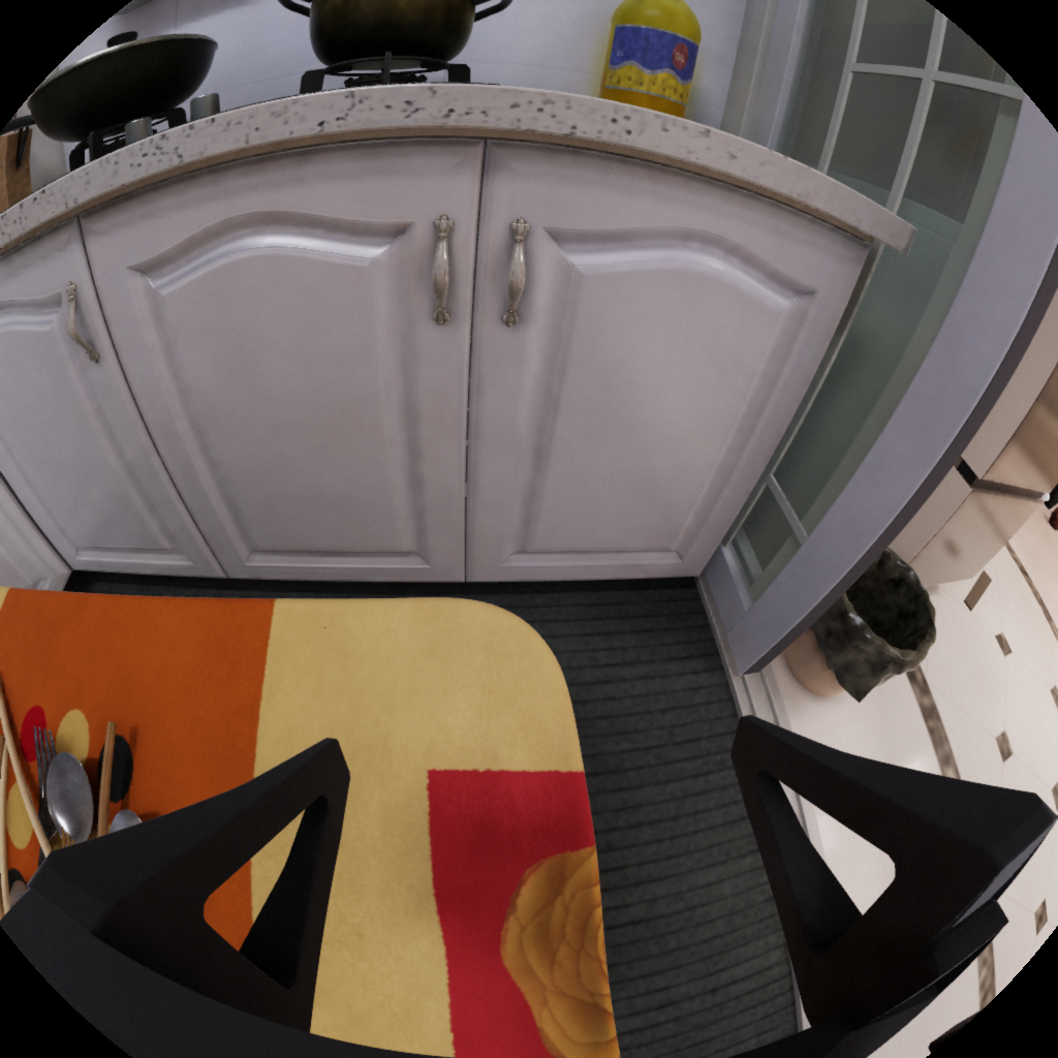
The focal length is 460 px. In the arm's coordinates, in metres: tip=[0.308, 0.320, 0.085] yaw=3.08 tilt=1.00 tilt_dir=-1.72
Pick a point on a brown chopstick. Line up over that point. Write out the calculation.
Brown chopstick: at (110, 735)
Where the gripper would land: (508, 806)
Gap right in the picture ≈ -0.208 m
Gap up in the picture ≈ 0.002 m
Picture right, in the arm's axes = (cos(yaw), sin(yaw)) = (cos(3.08), sin(3.08)) = (-0.998, 0.062)
Picture up, in the arm's axes = (-sin(yaw), cos(yaw)) = (-0.062, -0.998)
Move = gap right * picture right + gap up * picture up = -0.208 * (-0.998, 0.062) + 0.002 * (-0.062, -0.998) = (0.207, -0.015) m
New position = tip + move = (0.308, 0.320) + (0.207, -0.015) = (0.515, 0.305) m
Distance to move = sqrt(0.207^2 + (-0.015)^2) = 0.208 m
Lined up before moving (within 0.02 m)? 0.208 >= 0.02, so no
